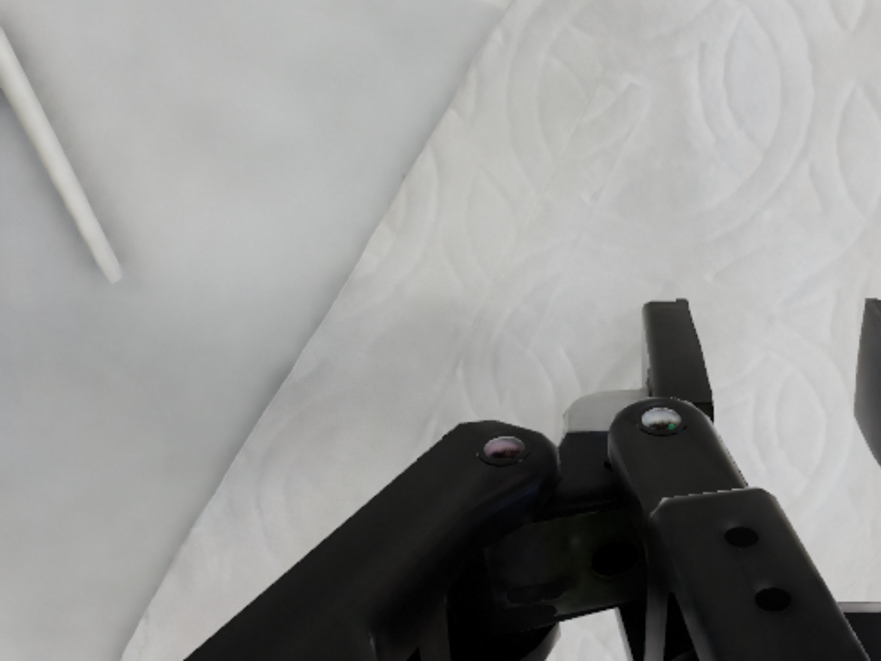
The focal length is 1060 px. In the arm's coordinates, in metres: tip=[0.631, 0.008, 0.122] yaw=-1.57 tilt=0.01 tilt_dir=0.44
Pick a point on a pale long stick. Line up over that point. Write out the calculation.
Pale long stick: at (54, 158)
Spot straight below the gripper: (726, 258)
Offset right in the picture ≈ -0.129 m
Offset up in the picture ≈ 0.022 m
Picture right, in the arm's axes = (cos(yaw), sin(yaw)) = (cos(-1.57), sin(-1.57)) = (0.001, -1.000)
Picture up, in the arm's axes = (-sin(yaw), cos(yaw)) = (1.000, 0.001)
Move = offset right × picture right + offset up × picture up = -0.129 × (0.001, -1.000) + 0.022 × (1.000, 0.001) = (0.022, 0.129) m
New position = tip + move = (0.631, 0.008) + (0.022, 0.129) = (0.653, 0.137) m
Distance to move = √(0.022² + 0.129²) = 0.131 m
Already lined up (within 0.02 m)? 0.131 ≥ 0.02, so no
